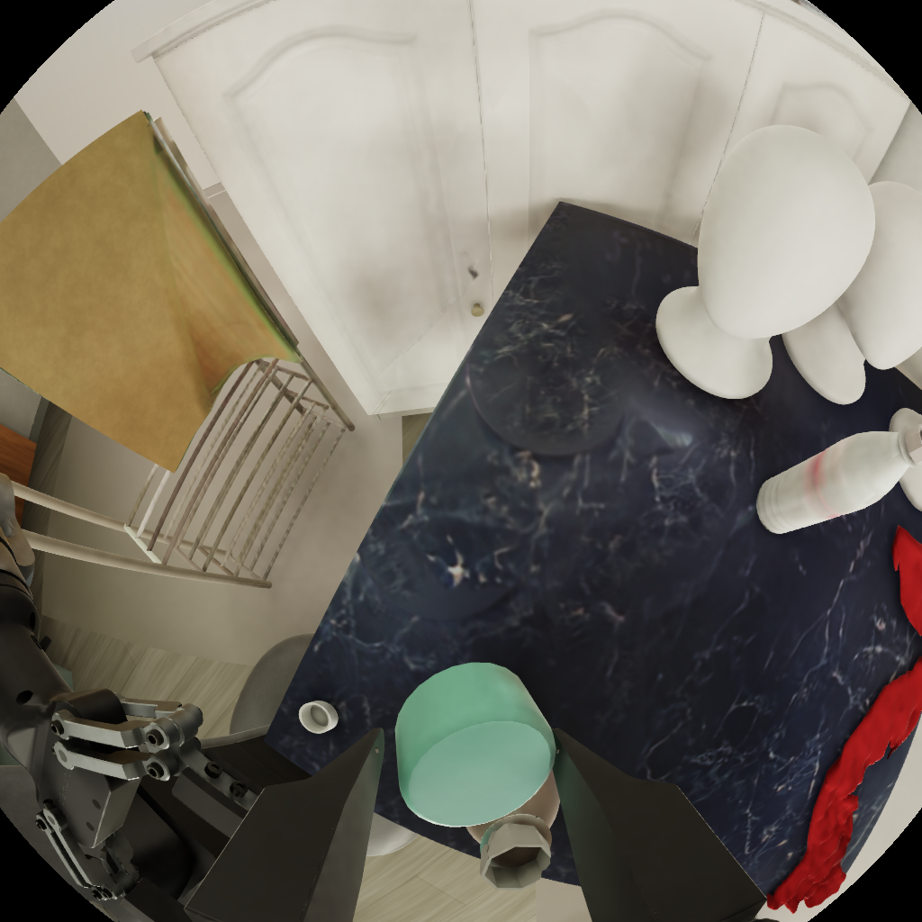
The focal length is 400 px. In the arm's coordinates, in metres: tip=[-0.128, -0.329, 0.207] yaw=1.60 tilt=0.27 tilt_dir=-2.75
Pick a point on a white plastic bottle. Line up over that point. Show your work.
White plastic bottle: pixel (815, 487)
Going straight down, the gripper lands at: (493, 636)
Gap right in the image ≈ 0.284 m
Gap up in the image ≈ 0.094 m
Image right, in the arm's axes = (cos(yaw), sin(yaw)) = (cos(1.60), sin(1.60)) = (-0.029, 1.000)
Image up, in the arm's axes = (-sin(yaw), cos(yaw)) = (-1.000, -0.029)
Move = gap right · image right + gap up · image up = 0.284 · (-0.029, 1.000) + 0.094 · (-1.000, -0.029) = (-0.102, 0.281) m
Target = tip + move = (-0.128, -0.329) + (-0.102, 0.281) = (-0.230, -0.048) m
Length of the move = √((-0.102)² + 0.281²) = 0.299 m
Lined up to begin with (within 0.02 m)? 0.299 ≥ 0.02, so no
